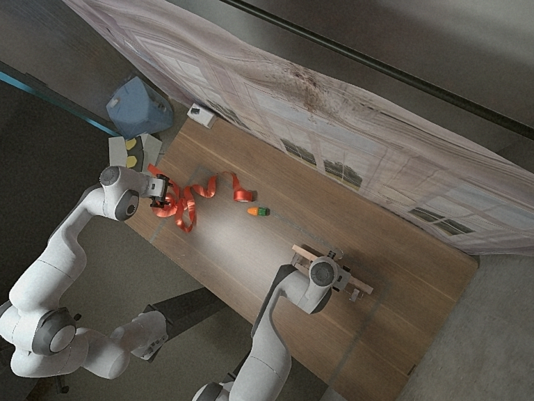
Could a parallel gripper set to 80 cm close around the blue bin at pixel (140,101)? Answer yes or no. Answer: Yes
Depth reading at the red orange ribbon at pixel (179,210) in centimetres? Answer: 137 cm
Please tell me the depth of the blue bin at pixel (140,101) as seen from the camera. Use centimetres. Answer: 218 cm
